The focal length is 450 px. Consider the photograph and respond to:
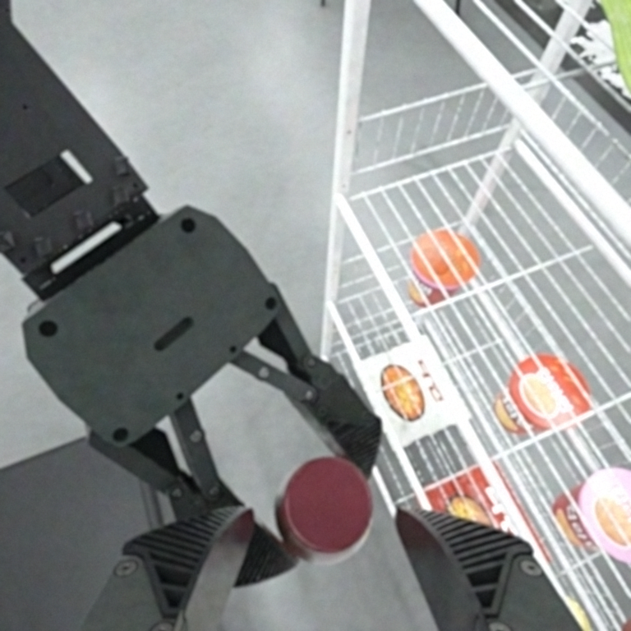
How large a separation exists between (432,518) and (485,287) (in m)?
0.386

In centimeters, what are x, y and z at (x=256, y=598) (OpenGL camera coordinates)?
(-11.2, -54.2, -86.3)

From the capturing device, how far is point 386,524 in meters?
0.920

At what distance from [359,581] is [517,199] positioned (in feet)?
3.518

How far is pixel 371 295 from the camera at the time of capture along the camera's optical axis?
1157 millimetres

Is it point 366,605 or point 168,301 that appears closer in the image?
point 168,301

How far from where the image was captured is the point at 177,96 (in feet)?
4.874

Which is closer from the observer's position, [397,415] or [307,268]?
[397,415]

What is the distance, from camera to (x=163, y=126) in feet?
4.669

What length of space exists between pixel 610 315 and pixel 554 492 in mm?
478

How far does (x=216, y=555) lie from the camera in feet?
0.427

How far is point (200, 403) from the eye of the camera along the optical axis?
103.0 cm

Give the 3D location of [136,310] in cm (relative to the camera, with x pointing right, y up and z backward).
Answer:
(-5.9, 0.2, -14.8)

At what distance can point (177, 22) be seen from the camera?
1.663 m

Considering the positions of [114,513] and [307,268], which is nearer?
[114,513]

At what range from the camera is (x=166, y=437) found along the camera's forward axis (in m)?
0.178

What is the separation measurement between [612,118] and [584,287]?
67.5cm
